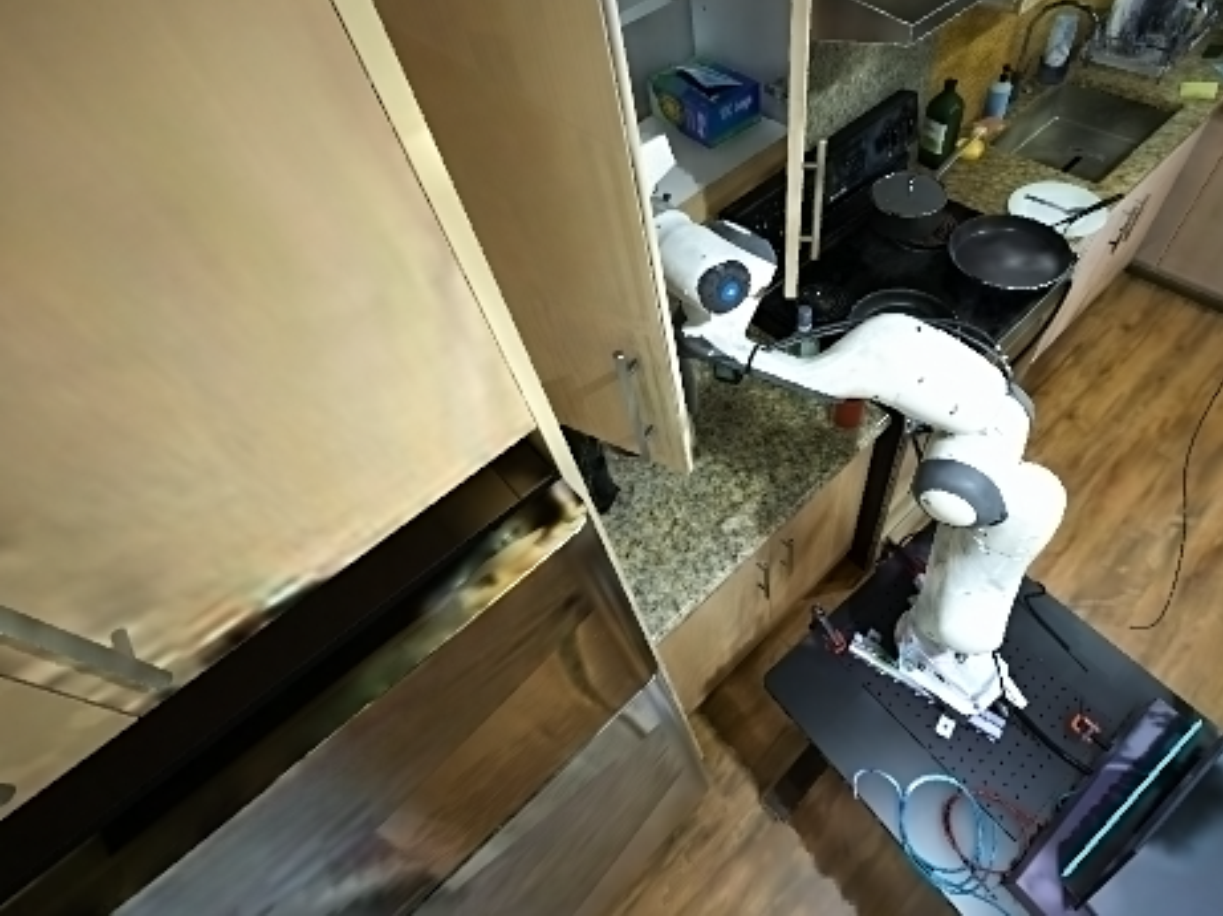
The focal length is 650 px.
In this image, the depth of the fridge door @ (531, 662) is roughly 0.69 meters.
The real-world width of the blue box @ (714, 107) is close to 0.21 meters.
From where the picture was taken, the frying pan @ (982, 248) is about 1.86 meters away.
